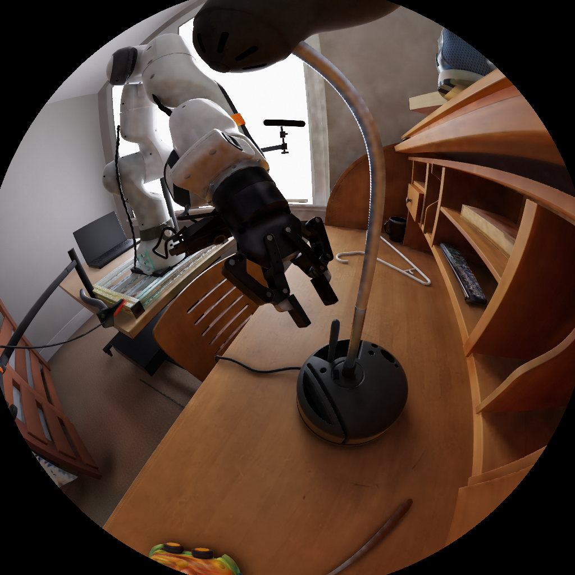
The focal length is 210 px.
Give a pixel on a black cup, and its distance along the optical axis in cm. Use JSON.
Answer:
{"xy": [398, 225], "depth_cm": 68.5}

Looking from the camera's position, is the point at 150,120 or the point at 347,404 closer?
the point at 347,404

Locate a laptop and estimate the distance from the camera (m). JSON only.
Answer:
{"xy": [106, 231], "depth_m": 1.001}

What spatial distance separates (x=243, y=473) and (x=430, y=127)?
0.656m

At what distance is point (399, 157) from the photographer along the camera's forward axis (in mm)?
610

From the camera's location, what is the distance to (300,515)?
151mm

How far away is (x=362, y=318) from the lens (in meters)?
0.192

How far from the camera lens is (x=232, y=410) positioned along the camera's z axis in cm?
28.9

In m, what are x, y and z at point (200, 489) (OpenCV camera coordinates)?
(-0.122, 0.282, 0.176)

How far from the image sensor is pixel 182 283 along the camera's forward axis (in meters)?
0.618

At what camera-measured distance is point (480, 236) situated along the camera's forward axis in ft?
0.629

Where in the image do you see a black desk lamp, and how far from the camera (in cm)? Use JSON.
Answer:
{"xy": [359, 396], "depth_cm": 22.4}

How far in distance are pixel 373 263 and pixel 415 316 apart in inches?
13.86

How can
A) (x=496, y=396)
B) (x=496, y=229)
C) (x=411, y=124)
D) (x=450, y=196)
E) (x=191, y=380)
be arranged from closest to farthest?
(x=496, y=396) → (x=496, y=229) → (x=450, y=196) → (x=411, y=124) → (x=191, y=380)

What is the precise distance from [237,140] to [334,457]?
41.0 centimetres

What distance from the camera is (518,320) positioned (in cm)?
10.9

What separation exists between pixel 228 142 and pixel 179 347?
0.460 m

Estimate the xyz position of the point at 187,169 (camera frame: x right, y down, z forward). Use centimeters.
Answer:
(-8.9, -10.5, 15.1)

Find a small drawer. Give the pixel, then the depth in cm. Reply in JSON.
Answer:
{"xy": [416, 205], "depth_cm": 45.3}

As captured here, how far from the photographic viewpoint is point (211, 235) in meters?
0.275

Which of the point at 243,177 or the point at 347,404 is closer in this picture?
the point at 243,177
